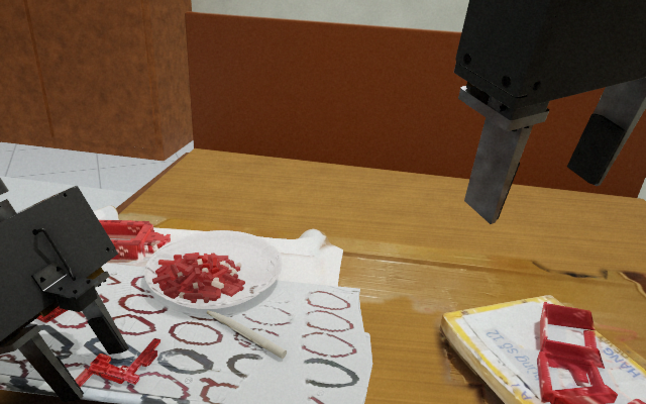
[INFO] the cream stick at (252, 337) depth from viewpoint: 0.50 m.
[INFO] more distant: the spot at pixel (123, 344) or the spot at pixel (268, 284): The spot at pixel (268, 284).
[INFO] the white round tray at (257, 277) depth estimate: 0.62 m.
